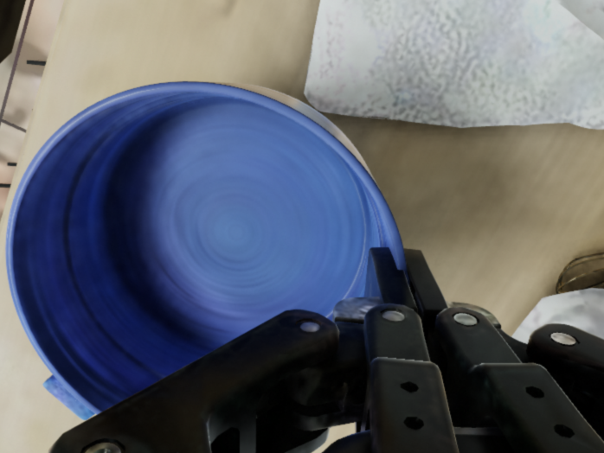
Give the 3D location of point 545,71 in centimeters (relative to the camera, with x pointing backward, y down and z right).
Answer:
(-21.2, -5.5, 8.7)

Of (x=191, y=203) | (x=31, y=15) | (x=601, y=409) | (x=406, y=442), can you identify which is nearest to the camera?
(x=406, y=442)

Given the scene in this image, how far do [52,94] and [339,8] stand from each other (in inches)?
4.71

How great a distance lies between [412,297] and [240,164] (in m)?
0.081

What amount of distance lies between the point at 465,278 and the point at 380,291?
0.124 m

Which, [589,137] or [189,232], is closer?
[189,232]

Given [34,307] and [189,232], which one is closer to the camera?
[34,307]

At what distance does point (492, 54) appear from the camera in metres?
0.211

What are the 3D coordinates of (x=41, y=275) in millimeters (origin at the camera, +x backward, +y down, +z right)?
(-173, 14, -76)

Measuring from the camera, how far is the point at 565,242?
24.6 centimetres

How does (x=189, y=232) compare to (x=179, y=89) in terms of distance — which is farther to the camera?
(x=189, y=232)

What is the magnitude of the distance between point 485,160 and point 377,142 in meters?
0.044

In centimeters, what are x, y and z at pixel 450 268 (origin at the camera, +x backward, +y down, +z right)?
(-25.3, 1.8, 6.4)

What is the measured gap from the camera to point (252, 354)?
0.353 ft

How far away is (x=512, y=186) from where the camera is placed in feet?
0.787

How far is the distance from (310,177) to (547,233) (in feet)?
0.375

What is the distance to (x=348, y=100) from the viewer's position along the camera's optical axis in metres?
0.221

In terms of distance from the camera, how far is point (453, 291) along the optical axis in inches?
10.12

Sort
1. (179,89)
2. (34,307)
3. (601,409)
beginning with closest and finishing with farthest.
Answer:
(601,409) < (179,89) < (34,307)

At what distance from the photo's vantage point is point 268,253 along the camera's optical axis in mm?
202

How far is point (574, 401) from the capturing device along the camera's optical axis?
4.96 inches

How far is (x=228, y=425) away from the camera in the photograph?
3.90 inches

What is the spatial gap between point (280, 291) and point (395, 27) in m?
0.102
